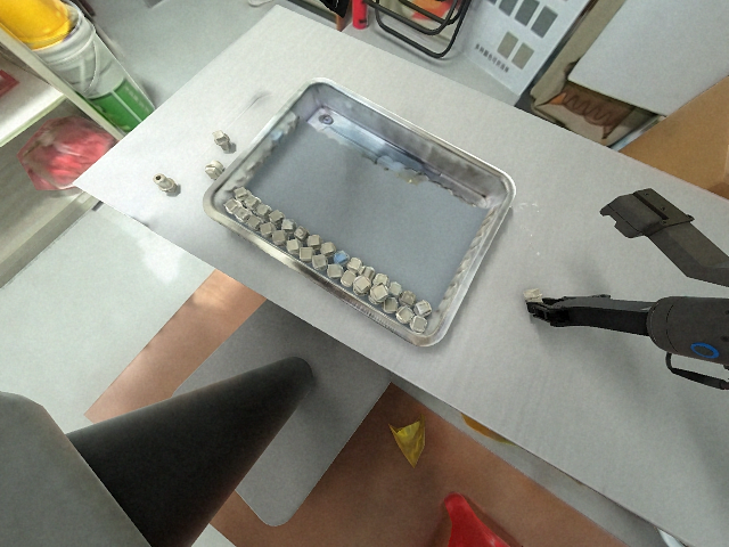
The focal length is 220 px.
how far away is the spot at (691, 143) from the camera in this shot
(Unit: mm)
782
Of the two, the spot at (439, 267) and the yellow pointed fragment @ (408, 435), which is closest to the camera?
spot at (439, 267)
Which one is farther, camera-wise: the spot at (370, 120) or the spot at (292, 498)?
spot at (292, 498)
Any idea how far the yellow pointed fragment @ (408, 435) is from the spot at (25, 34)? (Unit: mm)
2080
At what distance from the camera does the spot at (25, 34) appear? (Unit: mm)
818
